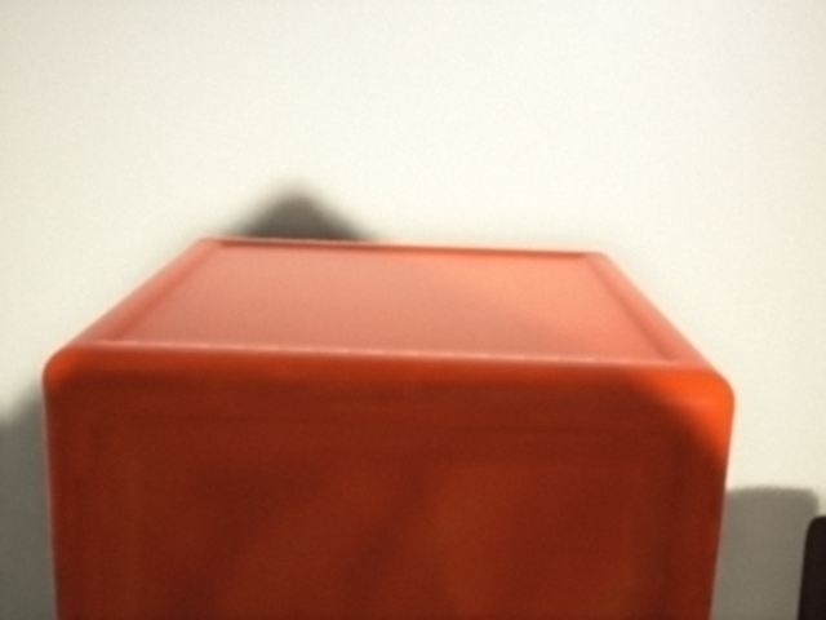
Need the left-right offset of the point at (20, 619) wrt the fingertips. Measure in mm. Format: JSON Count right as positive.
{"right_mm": -47}

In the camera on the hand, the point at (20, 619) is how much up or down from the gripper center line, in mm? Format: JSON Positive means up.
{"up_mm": -24}

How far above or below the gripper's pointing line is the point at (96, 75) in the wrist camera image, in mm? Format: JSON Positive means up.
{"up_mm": 49}

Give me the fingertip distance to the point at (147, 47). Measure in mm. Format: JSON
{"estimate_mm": 63}

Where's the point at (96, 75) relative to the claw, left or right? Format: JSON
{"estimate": "left"}

